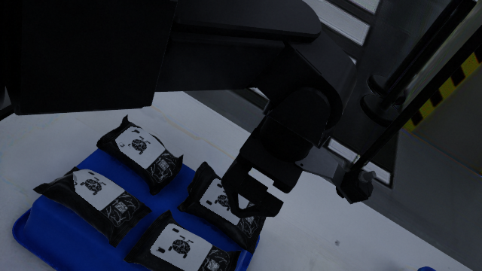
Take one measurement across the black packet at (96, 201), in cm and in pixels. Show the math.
True span ≈ 11.1 cm
Edge pixels: (61, 177), (133, 228)
Span in the image = √((133 − 61)² + (228 − 177)²) = 88 px
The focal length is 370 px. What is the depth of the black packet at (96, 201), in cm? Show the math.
Distance = focal length × true span / span in the image = 370 × 11.1 / 88 = 46.7 cm
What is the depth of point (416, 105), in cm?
170.3
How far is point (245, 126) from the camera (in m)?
2.00
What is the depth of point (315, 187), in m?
0.79
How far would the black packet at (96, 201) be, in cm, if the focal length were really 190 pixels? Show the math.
Distance = focal length × true span / span in the image = 190 × 11.1 / 88 = 24.0 cm
